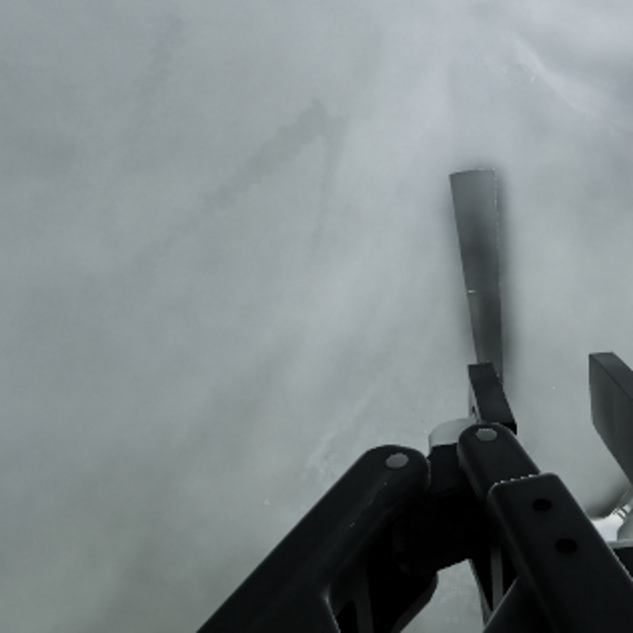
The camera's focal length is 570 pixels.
Q: The point at (563, 497) and the point at (511, 91): distance?
[A] 18.4 cm
[B] 4.6 cm
[C] 9.2 cm
A: [A]
Q: What's the distance to the point at (17, 623) from the camera position?
[A] 20.8 cm
[B] 37.3 cm
A: [A]
Q: What distance is the point at (143, 315) from the camera at?
[A] 6.2 cm
[B] 17.3 cm
[C] 10.4 cm
A: [B]
Q: Let me know the depth of the point at (557, 519).
[A] 8.1 cm
[B] 16.8 cm
A: [A]
Q: If you measured straight from the point at (143, 315) to the point at (185, 11) with a ruler, what would you get?
[A] 11.9 cm
[B] 8.2 cm
A: [B]
